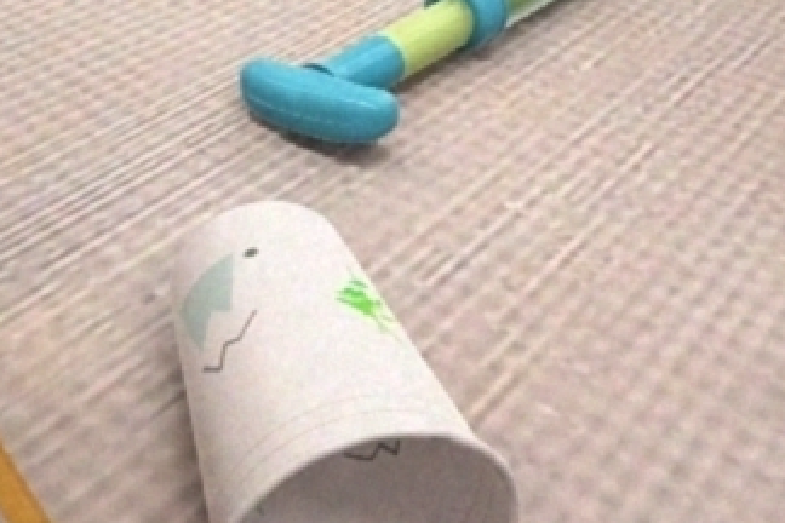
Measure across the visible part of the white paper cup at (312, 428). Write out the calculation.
Actual span ≈ 5.8 cm
Edges: (196, 445), (454, 408)
Apparent span = √((454 - 196)² + (445 - 408)²) = 261 px
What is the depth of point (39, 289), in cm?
33.7
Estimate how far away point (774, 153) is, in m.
0.423
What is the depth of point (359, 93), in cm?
39.4
